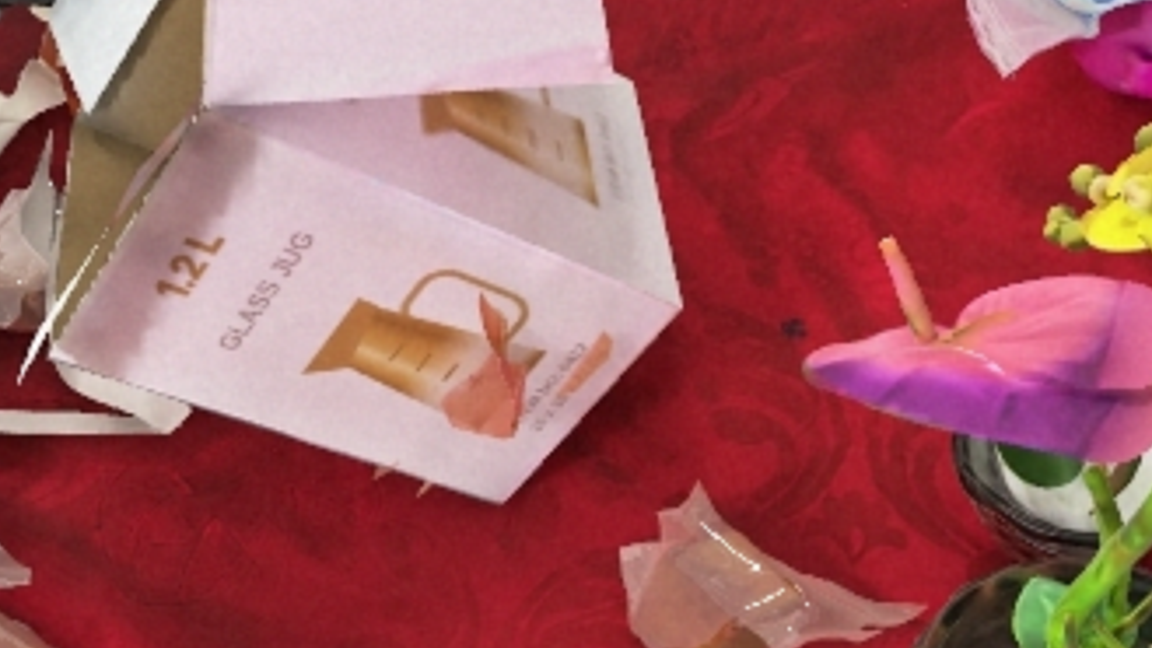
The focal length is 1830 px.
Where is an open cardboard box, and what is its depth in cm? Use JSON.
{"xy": [470, 103], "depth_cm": 84.5}
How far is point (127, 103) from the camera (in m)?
0.925
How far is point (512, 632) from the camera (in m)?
0.881
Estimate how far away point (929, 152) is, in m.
1.076
